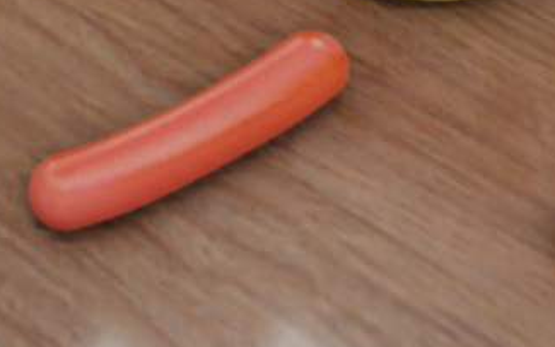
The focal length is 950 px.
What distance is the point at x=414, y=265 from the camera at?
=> Depth: 0.306 metres.
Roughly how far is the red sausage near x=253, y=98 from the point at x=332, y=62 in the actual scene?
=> Looks like 0.030 metres.
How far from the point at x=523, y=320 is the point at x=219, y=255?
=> Somewhere around 0.095 metres.
